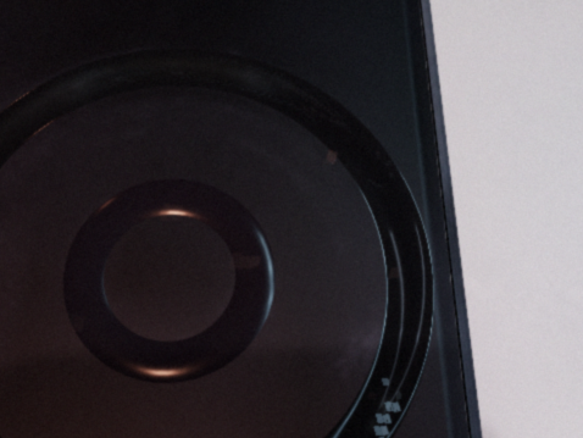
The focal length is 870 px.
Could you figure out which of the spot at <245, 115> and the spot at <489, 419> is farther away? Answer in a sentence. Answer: Between the spot at <245, 115> and the spot at <489, 419>, the one lying at greater depth is the spot at <489, 419>.
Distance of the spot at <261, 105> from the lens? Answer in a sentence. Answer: The spot at <261, 105> sits 11.0 cm from the camera.
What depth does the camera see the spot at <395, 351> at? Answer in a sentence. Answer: The distance between the lens and the spot at <395, 351> is 9.9 cm.
